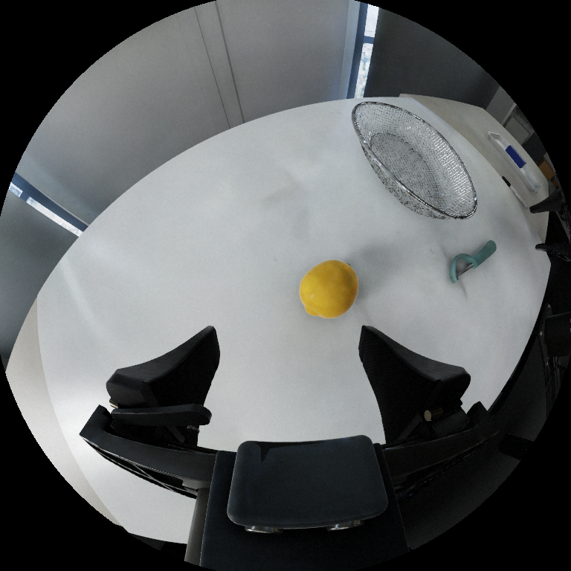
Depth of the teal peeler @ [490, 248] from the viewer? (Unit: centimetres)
22.0 centimetres
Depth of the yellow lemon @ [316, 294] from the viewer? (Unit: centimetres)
18.5 centimetres
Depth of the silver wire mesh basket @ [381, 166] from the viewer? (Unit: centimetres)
20.6 centimetres
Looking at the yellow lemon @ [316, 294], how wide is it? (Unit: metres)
0.059 metres
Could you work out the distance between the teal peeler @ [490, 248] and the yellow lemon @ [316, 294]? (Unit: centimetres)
34.0 centimetres
